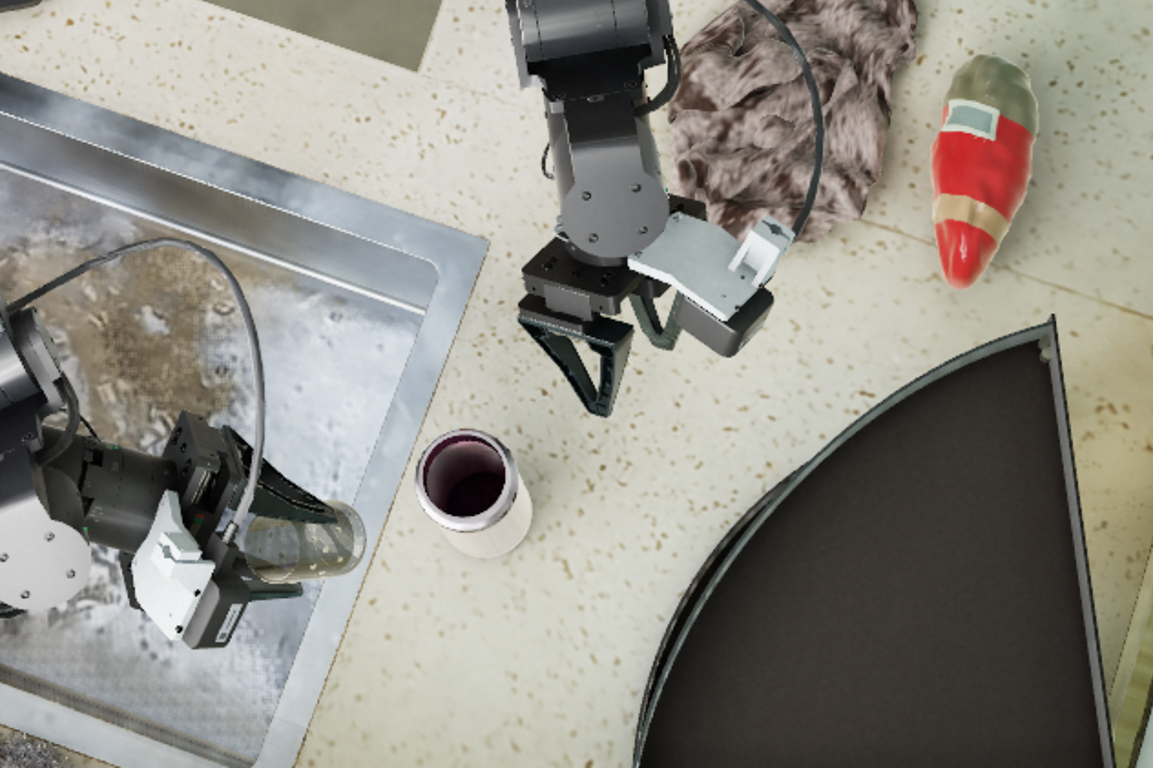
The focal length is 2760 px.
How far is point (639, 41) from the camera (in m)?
1.473
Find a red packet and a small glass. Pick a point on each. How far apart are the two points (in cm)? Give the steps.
Red packet: pixel (976, 217), depth ≈ 176.4 cm
Small glass: pixel (276, 546), depth ≈ 162.9 cm
Difference in the image plane ≈ 47.6 cm
Depth difference = 176.4 − 162.9 = 13.5 cm
Distance = √(difference in the image plane² + depth difference²) = √(47.6² + 13.5²) = 49.5 cm
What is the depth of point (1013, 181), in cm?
177.5
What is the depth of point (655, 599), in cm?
180.0
